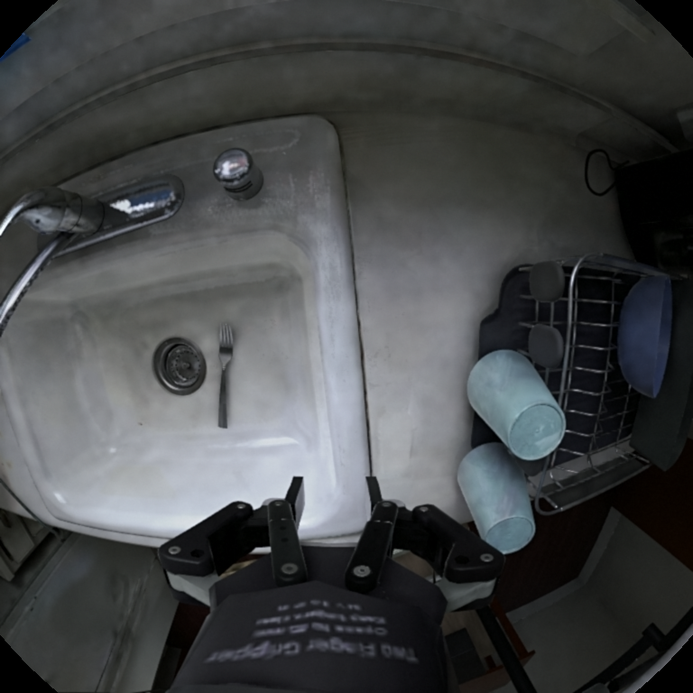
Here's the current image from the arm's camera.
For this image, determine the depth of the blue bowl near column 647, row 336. Approx. 24 cm
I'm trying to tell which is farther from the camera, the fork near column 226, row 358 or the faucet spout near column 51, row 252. The fork
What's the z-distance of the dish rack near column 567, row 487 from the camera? Approx. 33 cm
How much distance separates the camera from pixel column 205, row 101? Approx. 25 cm
